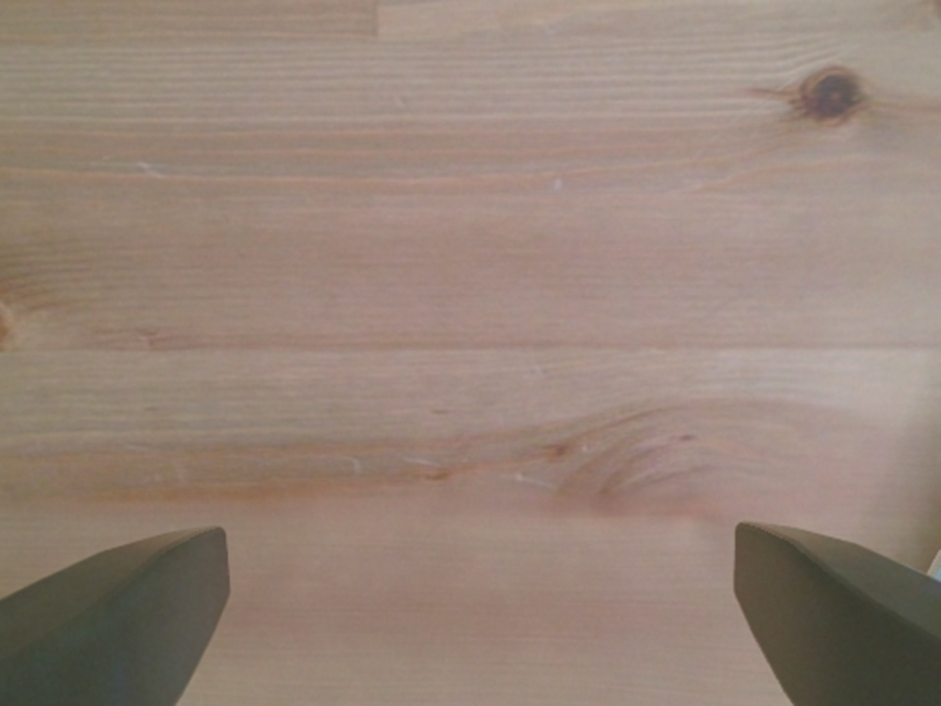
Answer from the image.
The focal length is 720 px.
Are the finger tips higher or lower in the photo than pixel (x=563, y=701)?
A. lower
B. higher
B
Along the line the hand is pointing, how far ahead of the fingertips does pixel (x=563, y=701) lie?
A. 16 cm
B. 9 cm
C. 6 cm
B
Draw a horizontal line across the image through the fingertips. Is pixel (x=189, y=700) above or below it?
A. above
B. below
B
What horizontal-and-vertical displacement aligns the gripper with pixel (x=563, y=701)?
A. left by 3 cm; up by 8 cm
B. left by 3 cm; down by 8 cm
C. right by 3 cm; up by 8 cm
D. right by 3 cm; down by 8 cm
D
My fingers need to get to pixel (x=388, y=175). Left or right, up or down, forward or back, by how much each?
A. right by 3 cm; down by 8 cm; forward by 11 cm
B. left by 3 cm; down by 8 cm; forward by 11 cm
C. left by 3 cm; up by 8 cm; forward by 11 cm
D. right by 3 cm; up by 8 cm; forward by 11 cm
C
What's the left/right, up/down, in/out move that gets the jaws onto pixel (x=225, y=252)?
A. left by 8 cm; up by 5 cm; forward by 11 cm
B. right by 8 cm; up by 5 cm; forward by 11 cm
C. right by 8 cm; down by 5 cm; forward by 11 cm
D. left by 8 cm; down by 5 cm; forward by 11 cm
A
